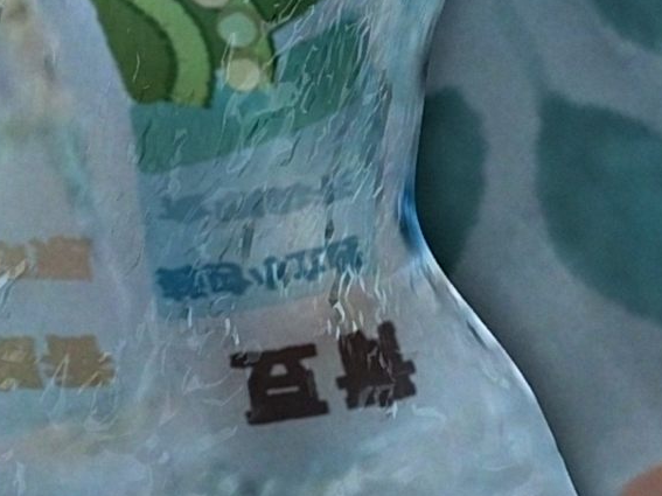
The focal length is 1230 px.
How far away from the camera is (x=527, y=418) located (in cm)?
19.5

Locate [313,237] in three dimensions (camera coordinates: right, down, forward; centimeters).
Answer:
(-0.3, -0.2, 18.2)

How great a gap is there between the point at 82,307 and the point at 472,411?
0.062 metres

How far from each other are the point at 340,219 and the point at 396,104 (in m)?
0.019

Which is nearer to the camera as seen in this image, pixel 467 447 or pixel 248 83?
pixel 248 83

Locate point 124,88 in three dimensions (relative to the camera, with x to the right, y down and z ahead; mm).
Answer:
(-30, -23, 179)

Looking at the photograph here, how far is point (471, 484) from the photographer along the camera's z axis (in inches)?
7.62

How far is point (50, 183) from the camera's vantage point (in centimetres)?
18.8

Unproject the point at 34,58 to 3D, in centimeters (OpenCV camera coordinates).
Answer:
(-4.5, -2.9, 18.6)

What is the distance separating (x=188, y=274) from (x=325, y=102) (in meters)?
0.033

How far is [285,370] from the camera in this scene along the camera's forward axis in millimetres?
186

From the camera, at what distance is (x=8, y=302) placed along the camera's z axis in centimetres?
19.1

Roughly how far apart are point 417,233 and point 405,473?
37 millimetres

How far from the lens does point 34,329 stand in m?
0.190

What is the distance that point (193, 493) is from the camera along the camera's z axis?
0.191 metres

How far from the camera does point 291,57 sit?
172 mm

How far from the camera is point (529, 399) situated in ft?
0.642

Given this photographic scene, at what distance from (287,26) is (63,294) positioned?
54 millimetres

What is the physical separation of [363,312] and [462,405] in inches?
0.88
